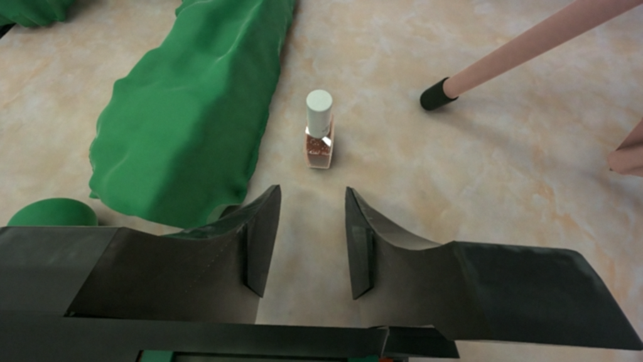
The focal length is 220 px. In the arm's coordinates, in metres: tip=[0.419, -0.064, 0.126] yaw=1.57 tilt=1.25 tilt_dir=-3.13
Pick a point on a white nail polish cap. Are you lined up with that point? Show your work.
White nail polish cap: pixel (316, 115)
Where the gripper would land if lowered straight down: (314, 196)
Gap right in the picture: about 0.001 m
Gap up in the picture: about 0.036 m
Picture right, in the arm's axes = (cos(yaw), sin(yaw)) = (cos(1.57), sin(1.57)) = (0.001, 1.000)
Picture up, in the arm's axes = (-sin(yaw), cos(yaw)) = (-1.000, 0.001)
Move = gap right * picture right + gap up * picture up = 0.001 * (0.001, 1.000) + 0.036 * (-1.000, 0.001) = (-0.036, 0.001) m
Goal = tip + move = (0.419, -0.064) + (-0.036, 0.001) = (0.383, -0.063) m
Distance to move = sqrt((-0.036)^2 + 0.001^2) = 0.036 m
Lined up (within 0.02 m)? 0.036 >= 0.02, so no
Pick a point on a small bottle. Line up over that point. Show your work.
Small bottle: pixel (318, 153)
Where the gripper would land if lowered straight down: (314, 196)
Gap right in the picture: about 0.002 m
Gap up in the picture: about 0.024 m
Picture right, in the arm's axes = (cos(yaw), sin(yaw)) = (cos(1.57), sin(1.57)) = (0.001, 1.000)
Picture up, in the arm's axes = (-sin(yaw), cos(yaw)) = (-1.000, 0.001)
Move = gap right * picture right + gap up * picture up = 0.002 * (0.001, 1.000) + 0.024 * (-1.000, 0.001) = (-0.024, 0.002) m
Goal = tip + move = (0.419, -0.064) + (-0.024, 0.002) = (0.395, -0.062) m
Distance to move = sqrt((-0.024)^2 + 0.002^2) = 0.024 m
Lined up already (within 0.02 m)? 0.024 >= 0.02, so no
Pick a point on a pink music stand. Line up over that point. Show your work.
Pink music stand: pixel (517, 53)
Where the gripper would land if lowered straight down: (314, 196)
Gap right in the picture: about 0.113 m
Gap up in the picture: about 0.069 m
Picture right, in the arm's axes = (cos(yaw), sin(yaw)) = (cos(1.57), sin(1.57)) = (0.001, 1.000)
Picture up, in the arm's axes = (-sin(yaw), cos(yaw)) = (-1.000, 0.001)
Move = gap right * picture right + gap up * picture up = 0.113 * (0.001, 1.000) + 0.069 * (-1.000, 0.001) = (-0.069, 0.113) m
Goal = tip + move = (0.419, -0.064) + (-0.069, 0.113) = (0.350, 0.049) m
Distance to move = sqrt((-0.069)^2 + 0.113^2) = 0.132 m
Lined up already (within 0.02 m)? 0.132 >= 0.02, so no
